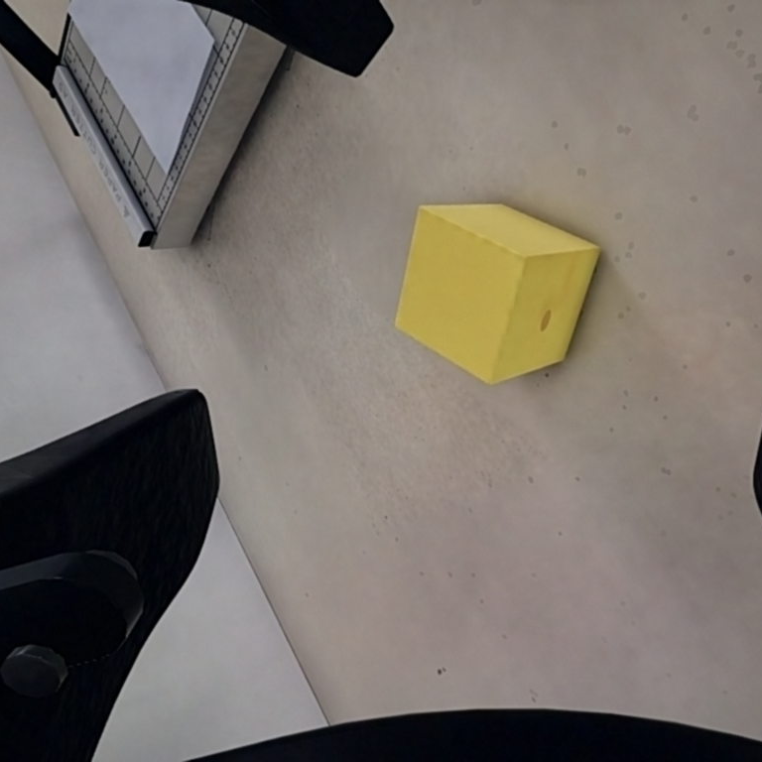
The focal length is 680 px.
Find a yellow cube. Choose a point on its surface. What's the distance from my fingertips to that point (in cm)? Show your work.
Where the fingertips would meet: pixel (484, 442), depth ≈ 12.2 cm
Yellow cube: pixel (478, 288), depth ≈ 28.5 cm
Ahead = object depth - fingertip depth = 28.5 - 12.2 = 16.3 cm
Right of the fingertips ≈ 0.0 cm
Down from the fingertips ≈ -5.0 cm
Total distance = √(ahead² + right² + down²) = √(16.3² + 0.0² + (-5.0)²) = 17.0 cm
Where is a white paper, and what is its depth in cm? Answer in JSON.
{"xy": [160, 59], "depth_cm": 43.8}
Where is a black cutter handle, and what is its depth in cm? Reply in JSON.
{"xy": [36, 54], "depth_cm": 52.7}
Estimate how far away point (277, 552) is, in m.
0.551
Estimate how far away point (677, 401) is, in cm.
30.5
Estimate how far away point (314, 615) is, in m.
0.536
